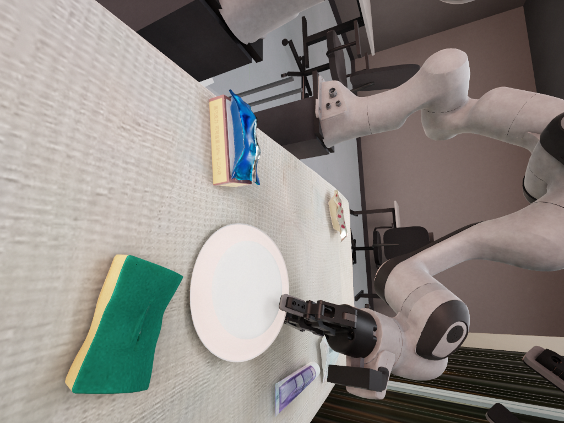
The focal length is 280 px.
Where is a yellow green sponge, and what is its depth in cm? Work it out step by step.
Pixel: (124, 298)
Endpoints: (92, 319), (156, 345)
Size in the image = sqrt((156 - 92)**2 + (345 - 319)**2) = 69 px
Physical size ~ 5.7 cm
Depth = focal length * physical size / size in the image = 280 * 5.7 / 69 = 23.1 cm
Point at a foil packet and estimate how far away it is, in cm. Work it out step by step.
Pixel: (335, 215)
Endpoints: (333, 195), (342, 240)
Size in the image = sqrt((342 - 333)**2 + (240 - 195)**2) = 46 px
Physical size ~ 14.2 cm
Depth = focal length * physical size / size in the image = 280 * 14.2 / 46 = 86.4 cm
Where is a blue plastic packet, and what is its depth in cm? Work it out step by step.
Pixel: (247, 164)
Endpoints: (244, 102), (246, 180)
Size in the image = sqrt((246 - 244)**2 + (180 - 102)**2) = 78 px
Physical size ~ 10.5 cm
Depth = focal length * physical size / size in the image = 280 * 10.5 / 78 = 37.7 cm
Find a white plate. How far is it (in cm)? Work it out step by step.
Pixel: (245, 299)
Endpoints: (229, 361), (248, 224)
Size in the image = sqrt((248 - 229)**2 + (361 - 224)**2) = 138 px
Physical size ~ 17.7 cm
Depth = focal length * physical size / size in the image = 280 * 17.7 / 138 = 35.9 cm
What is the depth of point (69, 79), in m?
0.221
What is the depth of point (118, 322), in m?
0.216
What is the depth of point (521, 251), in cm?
46.1
